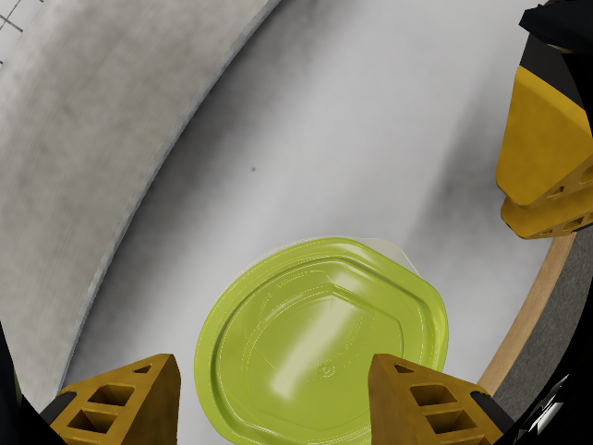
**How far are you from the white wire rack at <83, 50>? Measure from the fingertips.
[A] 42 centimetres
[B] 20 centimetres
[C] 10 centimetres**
[B]

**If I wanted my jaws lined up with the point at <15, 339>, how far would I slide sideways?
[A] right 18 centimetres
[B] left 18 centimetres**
[B]

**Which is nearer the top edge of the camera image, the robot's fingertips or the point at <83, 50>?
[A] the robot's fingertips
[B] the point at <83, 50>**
[B]

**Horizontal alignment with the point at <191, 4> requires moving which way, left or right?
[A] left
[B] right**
[A]

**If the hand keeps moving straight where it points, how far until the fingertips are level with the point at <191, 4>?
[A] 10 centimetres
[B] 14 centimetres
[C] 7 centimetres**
[B]

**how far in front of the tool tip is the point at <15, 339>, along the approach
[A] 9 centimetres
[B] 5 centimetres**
[B]

